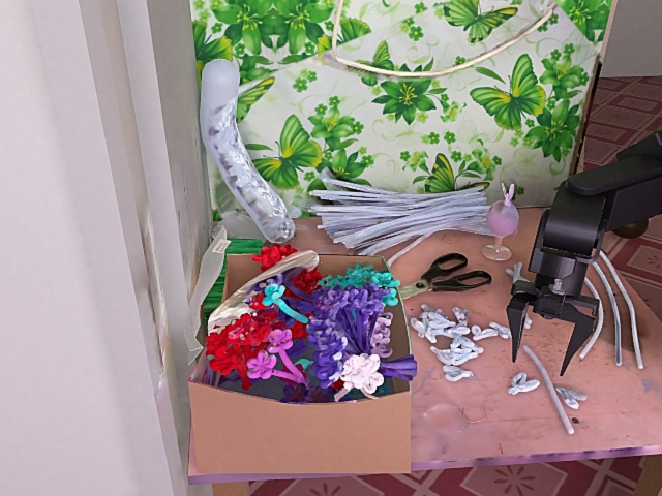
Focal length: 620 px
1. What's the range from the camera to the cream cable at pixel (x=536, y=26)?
101.8 centimetres.
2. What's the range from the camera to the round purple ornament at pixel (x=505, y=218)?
102.2 centimetres.
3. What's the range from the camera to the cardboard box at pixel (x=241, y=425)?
63.8 centimetres.
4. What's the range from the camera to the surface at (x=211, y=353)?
66.6 centimetres.
